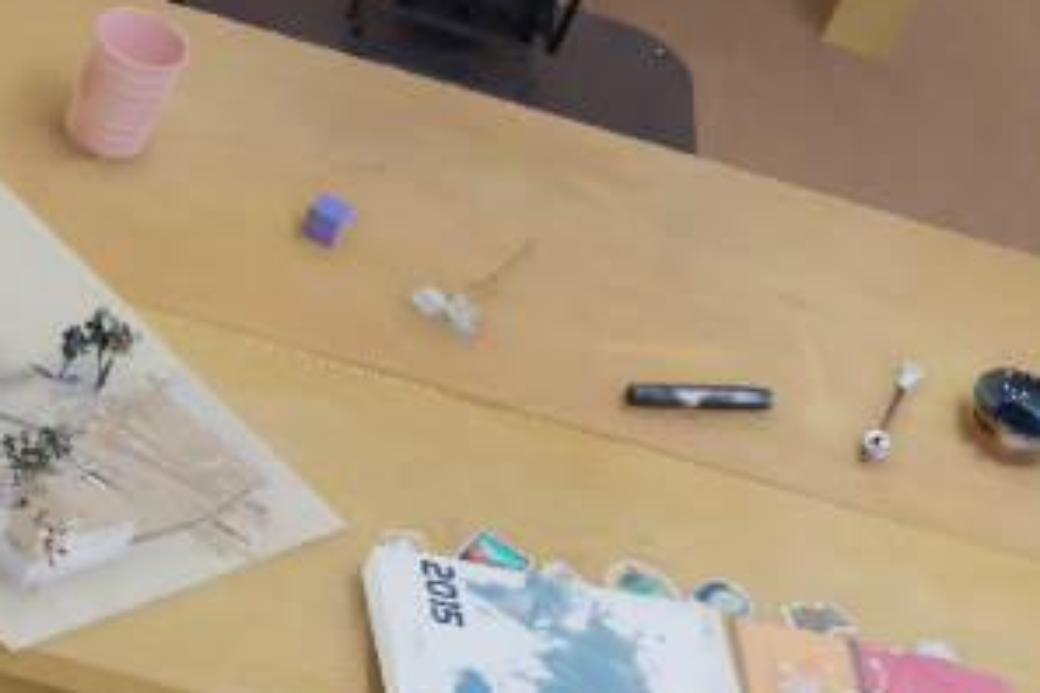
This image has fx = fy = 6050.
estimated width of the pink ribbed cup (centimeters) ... 7
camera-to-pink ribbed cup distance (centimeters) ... 478
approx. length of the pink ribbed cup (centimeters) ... 12
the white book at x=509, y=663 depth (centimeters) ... 447
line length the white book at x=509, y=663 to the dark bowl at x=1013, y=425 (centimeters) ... 67
